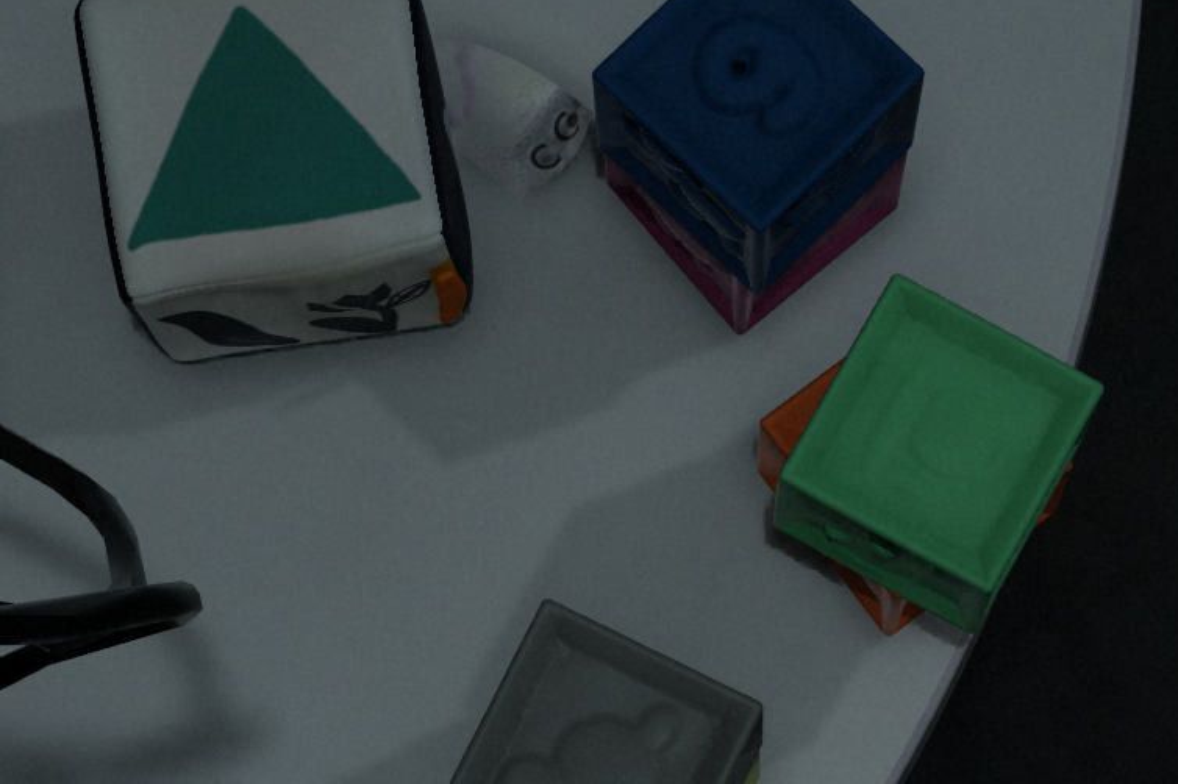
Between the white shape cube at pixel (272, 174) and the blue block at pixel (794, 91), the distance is 124 mm.
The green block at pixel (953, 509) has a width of 55 mm.
